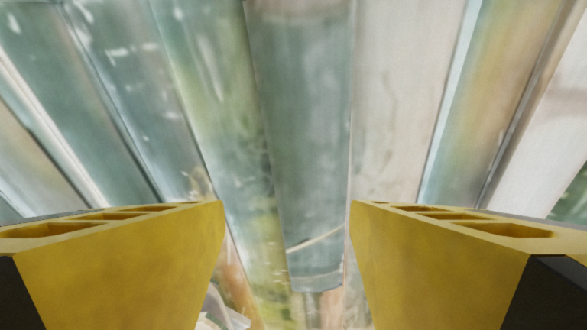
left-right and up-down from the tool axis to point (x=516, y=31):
Right: 109 mm, up: 73 mm
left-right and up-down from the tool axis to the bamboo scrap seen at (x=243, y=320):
Left: 47 mm, down: 167 mm
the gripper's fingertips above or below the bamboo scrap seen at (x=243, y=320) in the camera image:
Above
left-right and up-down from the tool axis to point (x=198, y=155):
Left: 58 mm, up: 8 mm
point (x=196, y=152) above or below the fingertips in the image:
Above
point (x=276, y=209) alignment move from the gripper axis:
Left: 10 mm, down: 34 mm
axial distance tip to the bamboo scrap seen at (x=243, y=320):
83 mm
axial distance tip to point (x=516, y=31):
44 mm
